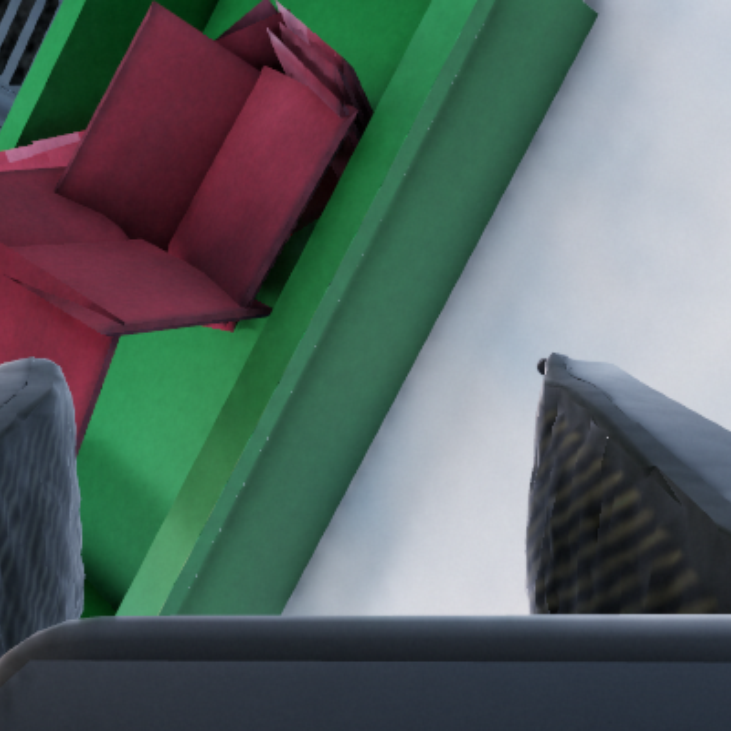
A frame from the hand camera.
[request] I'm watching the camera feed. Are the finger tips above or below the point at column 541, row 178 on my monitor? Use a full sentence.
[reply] The finger tips appear below the point at column 541, row 178 in the photo.
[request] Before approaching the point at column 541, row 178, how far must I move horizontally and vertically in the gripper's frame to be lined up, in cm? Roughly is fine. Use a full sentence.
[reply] The in-plane displacement from the gripper axis to the point at column 541, row 178 amounts to 9 centimetres to the right and 9 centimetres down.
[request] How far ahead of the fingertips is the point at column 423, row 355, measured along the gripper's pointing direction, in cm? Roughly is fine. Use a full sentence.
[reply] Measured along the approach axis, the fingertips are short of the point at column 423, row 355 by 41 centimetres.
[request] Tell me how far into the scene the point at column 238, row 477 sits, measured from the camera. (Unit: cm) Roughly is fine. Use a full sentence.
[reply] The depth of the point at column 238, row 477 is 50 centimetres.
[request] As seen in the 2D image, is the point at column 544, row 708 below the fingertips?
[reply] Yes.
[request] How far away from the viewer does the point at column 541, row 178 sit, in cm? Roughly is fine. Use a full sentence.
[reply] The point at column 541, row 178 lies at roughly 54 centimetres from the camera.
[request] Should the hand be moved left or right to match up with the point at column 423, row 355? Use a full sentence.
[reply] Relative to the gripper, the point at column 423, row 355 is on the right.
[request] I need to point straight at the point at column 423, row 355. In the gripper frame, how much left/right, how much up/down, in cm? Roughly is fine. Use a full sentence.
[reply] To line the gripper up with the point at column 423, row 355 in its own frame, it should move 5 centimetres to the right and 16 centimetres down.
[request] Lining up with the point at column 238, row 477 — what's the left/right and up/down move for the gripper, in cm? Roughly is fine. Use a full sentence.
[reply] The alignment correction needed for the point at column 238, row 477 in the end effector's frame is 2 centimetres to the left and 18 centimetres down.
